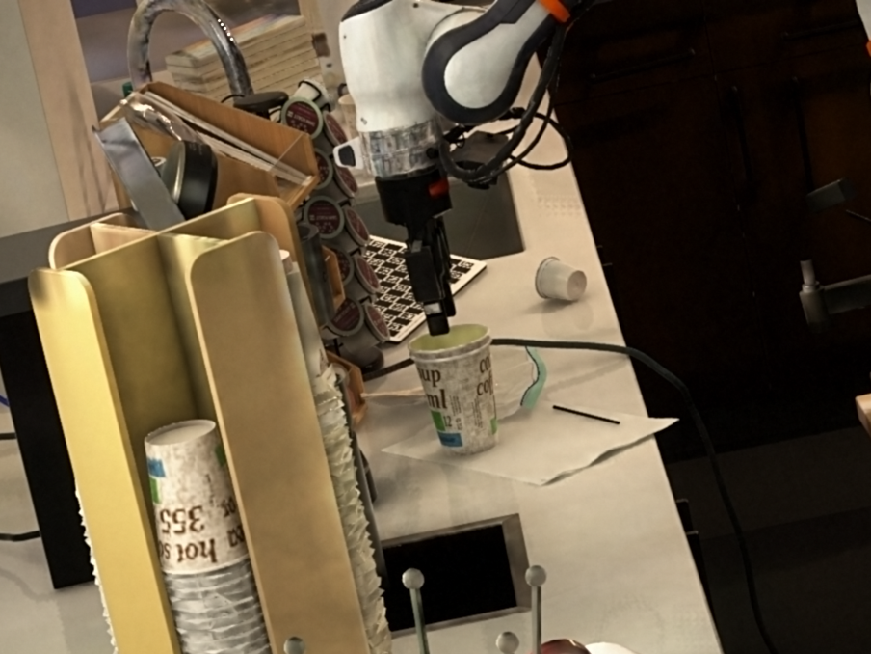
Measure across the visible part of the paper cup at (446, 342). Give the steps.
True size ≈ 8.6 cm
Endpoints: (411, 351), (490, 331)
Apparent size = √((490 − 411)² + (351 − 331)²) = 81 px
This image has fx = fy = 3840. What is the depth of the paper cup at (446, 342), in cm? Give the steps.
Depth = focal length × true size ÷ apparent size = 3840 × 8.6 ÷ 81 = 407.7 cm
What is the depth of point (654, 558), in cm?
364.1
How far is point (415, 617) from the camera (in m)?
2.491
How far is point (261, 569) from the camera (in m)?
3.244
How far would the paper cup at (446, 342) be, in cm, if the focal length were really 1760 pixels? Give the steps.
Depth = focal length × true size ÷ apparent size = 1760 × 8.6 ÷ 81 = 186.9 cm
